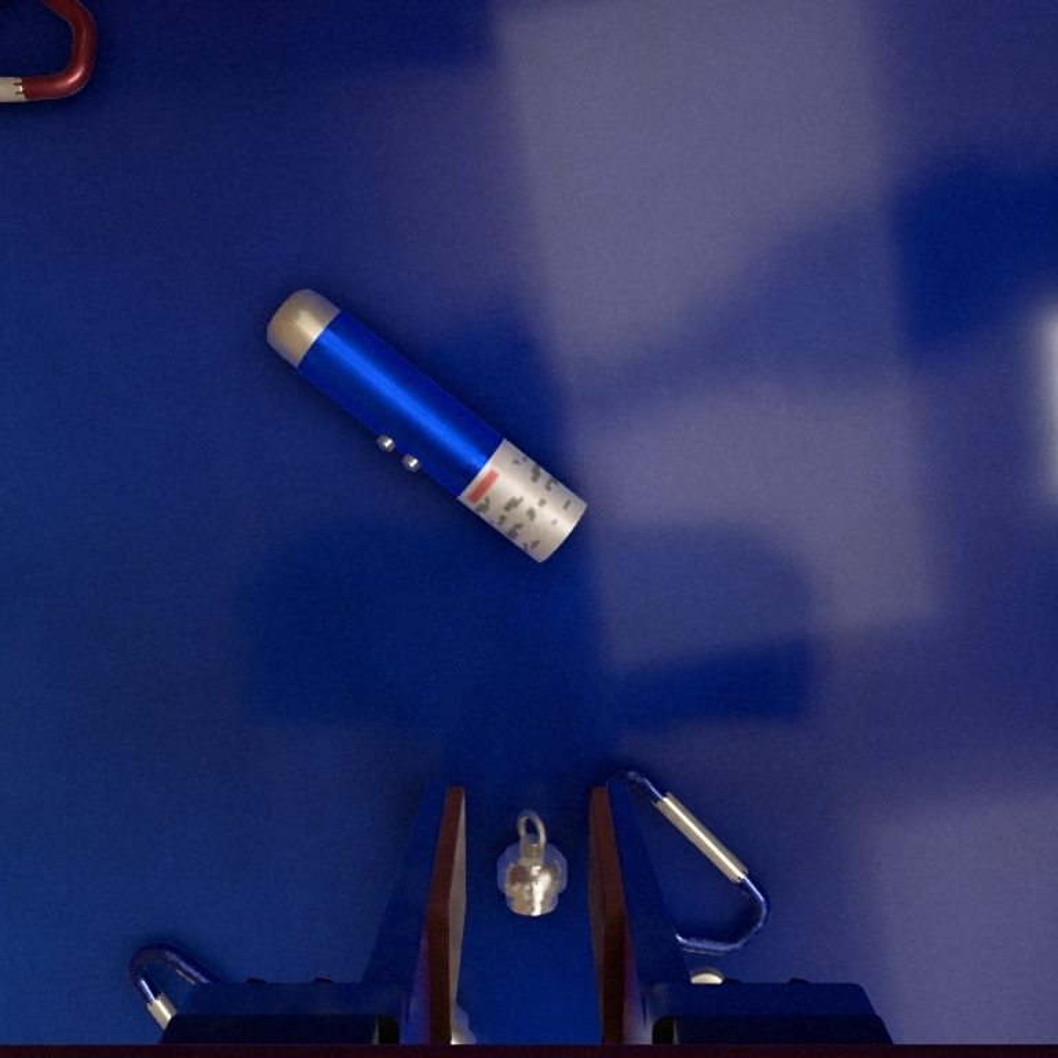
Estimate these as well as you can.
I'm curious how wide the blue pen light near [503, 492] is. Tell me briefly.
Somewhere near 0.5 inches.
From the image, estimate how long the blue pen light near [503, 492] really is. Tell me briefly.
Somewhere around 2.4 inches.
How distant is the silver end cap near [524, 864] from the blue pen light near [503, 492]? Tell me briefly.
Looks like 2.8 inches.
